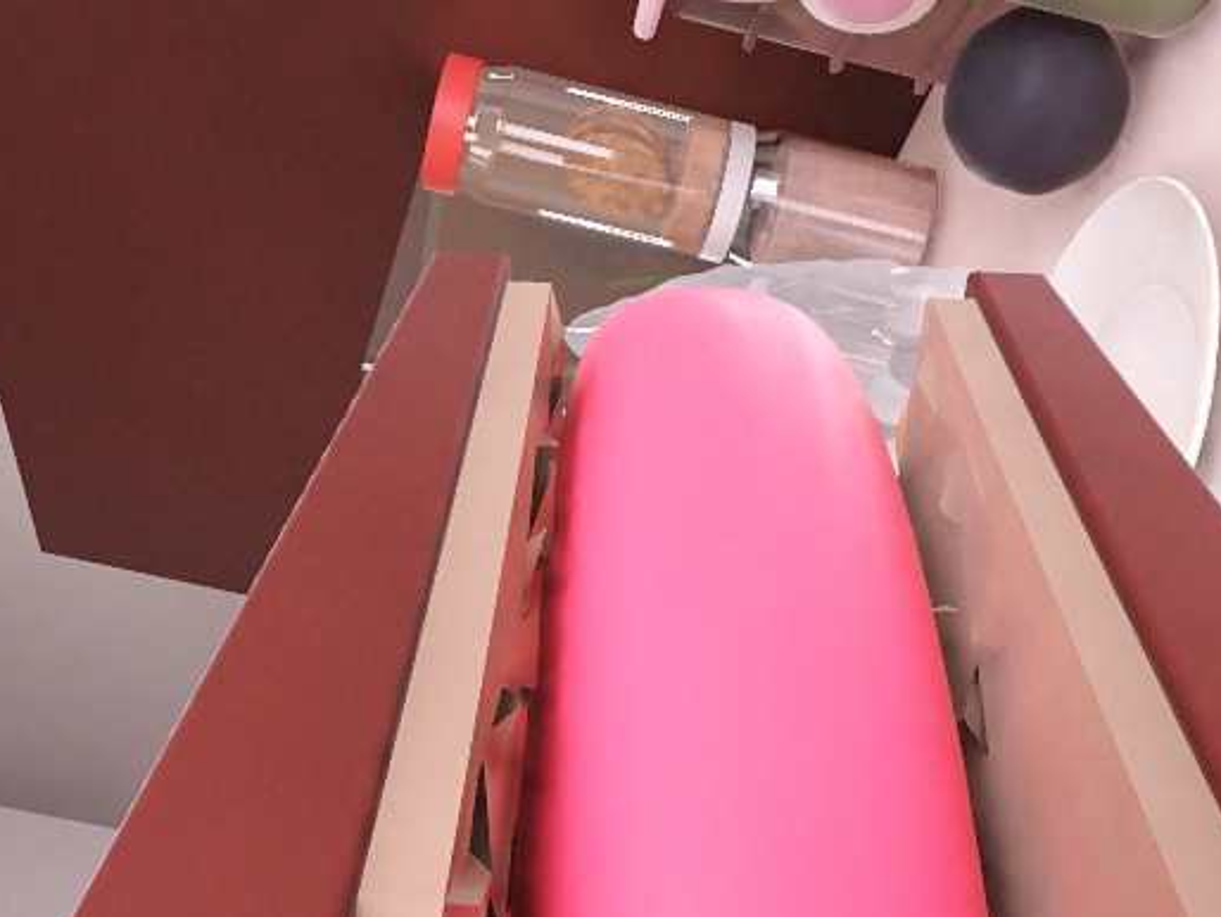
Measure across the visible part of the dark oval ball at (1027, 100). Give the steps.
Physical span ≈ 8.0 cm
Opposite edges: (947, 81), (1125, 125)
Span in the image = √((1125 - 947)² + (125 - 81)²) = 183 px
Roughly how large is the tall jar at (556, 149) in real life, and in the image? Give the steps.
Physical span ≈ 16.1 cm
Opposite edges: (466, 127), (719, 190)
Span in the image = √((719 - 466)² + (190 - 127)²) = 261 px
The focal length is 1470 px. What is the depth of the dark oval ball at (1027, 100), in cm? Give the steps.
Distance = focal length × physical span / span in the image = 1470 × 8.0 / 183 = 64.3 cm
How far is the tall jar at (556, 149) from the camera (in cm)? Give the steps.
Distance = focal length × physical span / span in the image = 1470 × 16.1 / 261 = 90.7 cm
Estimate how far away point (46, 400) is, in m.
1.522
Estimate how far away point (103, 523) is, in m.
1.730
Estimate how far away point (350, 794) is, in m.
0.035
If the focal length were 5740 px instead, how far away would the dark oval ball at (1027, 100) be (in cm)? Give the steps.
Distance = focal length × physical span / span in the image = 5740 × 8.0 / 183 = 250.9 cm
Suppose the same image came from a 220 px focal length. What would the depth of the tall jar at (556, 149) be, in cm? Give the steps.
Distance = focal length × physical span / span in the image = 220 × 16.1 / 261 = 13.6 cm
